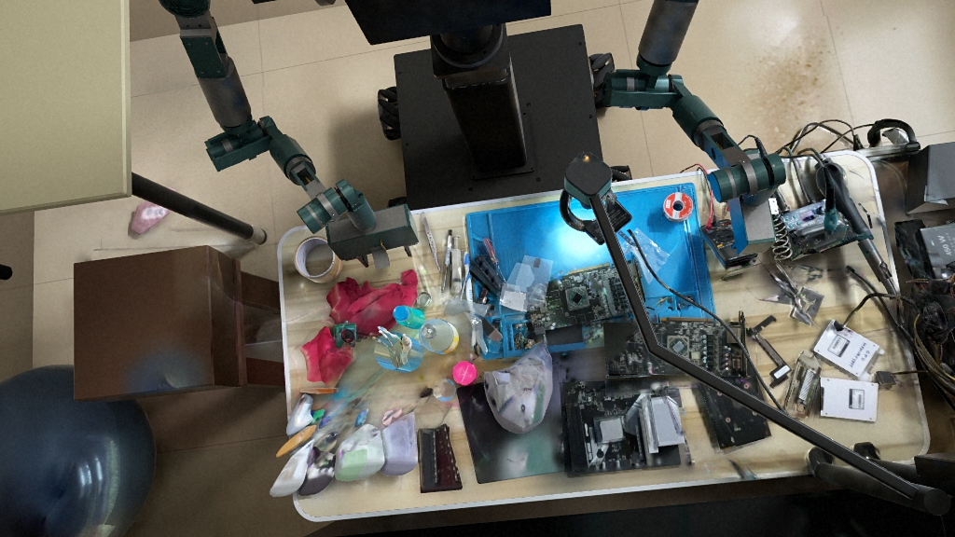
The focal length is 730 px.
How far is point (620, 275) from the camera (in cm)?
105.2
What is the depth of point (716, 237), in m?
1.376
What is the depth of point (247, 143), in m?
1.370
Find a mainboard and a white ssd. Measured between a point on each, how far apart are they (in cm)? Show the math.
Mainboard: at (615, 414), depth ≈ 138.6 cm
White ssd: at (852, 399), depth ≈ 133.9 cm
Gap across the image ≈ 42.6 cm
Depth gap = 138.6 − 133.9 = 4.7 cm
Total distance = √(gap across the image² + depth gap²) = √(42.6² + 4.7²) = 42.9 cm
